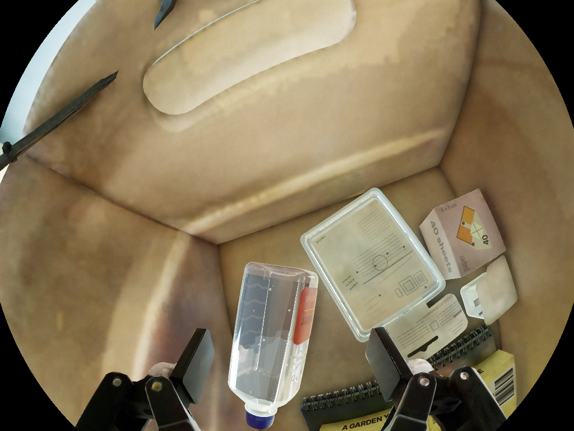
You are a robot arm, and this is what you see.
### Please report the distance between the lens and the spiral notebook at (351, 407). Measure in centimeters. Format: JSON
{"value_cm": 13.5}

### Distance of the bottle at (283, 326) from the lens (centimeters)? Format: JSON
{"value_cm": 14.3}

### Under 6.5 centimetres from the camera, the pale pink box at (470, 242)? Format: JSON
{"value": false}

